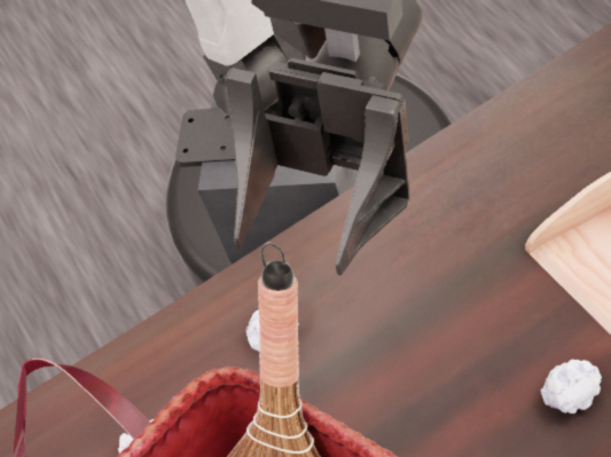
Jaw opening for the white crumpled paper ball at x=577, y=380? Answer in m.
Looks like 0.039 metres.

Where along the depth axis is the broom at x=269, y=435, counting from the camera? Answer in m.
I'd estimate 0.968 metres.

